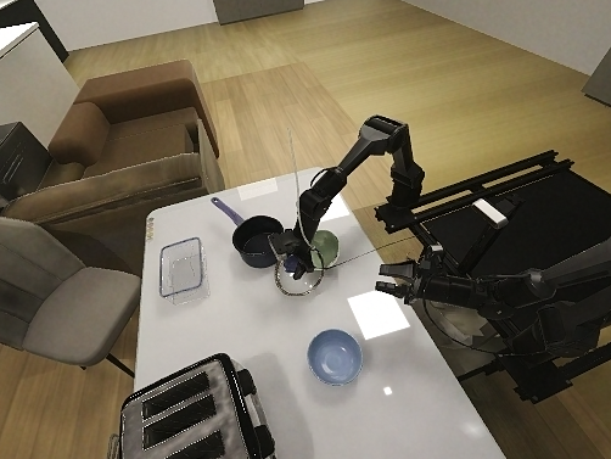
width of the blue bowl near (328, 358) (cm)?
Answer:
13.5 cm.
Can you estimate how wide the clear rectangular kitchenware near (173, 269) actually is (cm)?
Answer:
14.5 cm.
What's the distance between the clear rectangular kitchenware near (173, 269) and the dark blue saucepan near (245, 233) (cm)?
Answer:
25.4 cm.
